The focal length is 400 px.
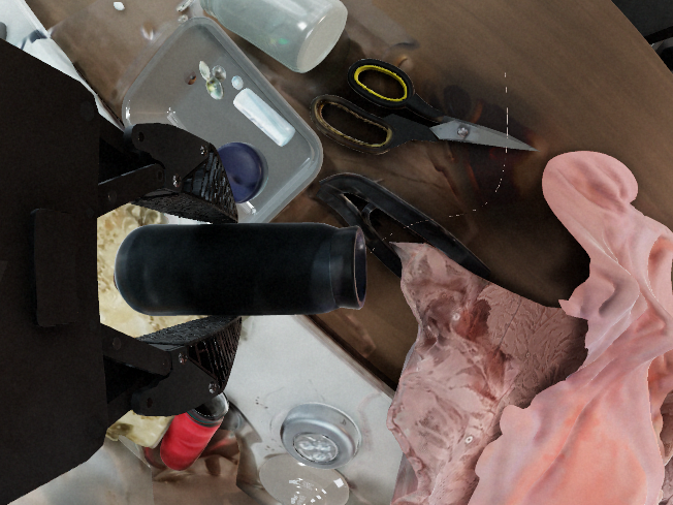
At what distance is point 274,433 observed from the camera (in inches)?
14.28

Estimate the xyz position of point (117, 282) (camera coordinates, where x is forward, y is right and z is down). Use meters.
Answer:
(0.181, -0.112, 0.015)

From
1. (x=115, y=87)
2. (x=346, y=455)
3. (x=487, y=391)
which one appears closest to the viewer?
(x=487, y=391)

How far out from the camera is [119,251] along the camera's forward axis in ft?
0.59

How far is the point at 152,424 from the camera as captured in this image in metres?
0.34

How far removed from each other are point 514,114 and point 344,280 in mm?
236

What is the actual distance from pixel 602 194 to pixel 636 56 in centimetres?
13.9

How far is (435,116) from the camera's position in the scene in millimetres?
297

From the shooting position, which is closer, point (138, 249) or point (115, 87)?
point (138, 249)

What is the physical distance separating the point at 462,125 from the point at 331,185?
119 mm

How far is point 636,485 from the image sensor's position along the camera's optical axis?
223 millimetres

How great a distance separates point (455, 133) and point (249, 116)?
17.1 centimetres

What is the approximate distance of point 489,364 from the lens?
0.900 ft

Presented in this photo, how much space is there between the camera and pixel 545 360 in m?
0.29

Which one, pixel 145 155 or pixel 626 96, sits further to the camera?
pixel 626 96

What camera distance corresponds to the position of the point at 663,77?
0.25 meters

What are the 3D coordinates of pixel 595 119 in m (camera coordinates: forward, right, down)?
(0.279, 0.223, -0.117)

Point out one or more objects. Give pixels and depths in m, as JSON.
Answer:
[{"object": "dark cylinder", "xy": [187, 286], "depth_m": 0.171}, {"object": "scissors", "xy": [408, 132], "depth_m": 0.305}, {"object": "round silver puck light", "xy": [318, 427], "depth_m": 0.317}]
